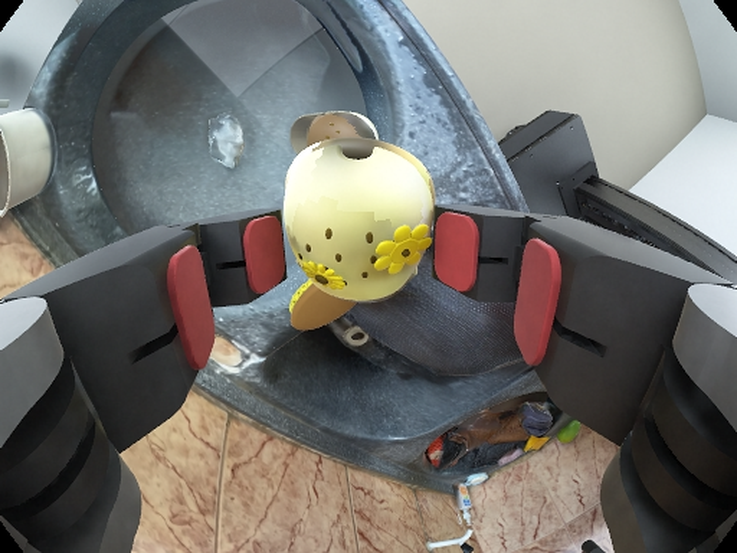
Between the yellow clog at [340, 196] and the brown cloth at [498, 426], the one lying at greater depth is the brown cloth.
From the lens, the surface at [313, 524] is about 41.9 centimetres away.
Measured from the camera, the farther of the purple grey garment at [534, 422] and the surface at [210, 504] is the purple grey garment at [534, 422].
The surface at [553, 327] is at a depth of 6.7 centimetres.
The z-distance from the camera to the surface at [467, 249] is 12.5 centimetres.
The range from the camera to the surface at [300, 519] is 40.9 centimetres.
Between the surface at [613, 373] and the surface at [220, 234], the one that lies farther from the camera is the surface at [220, 234].
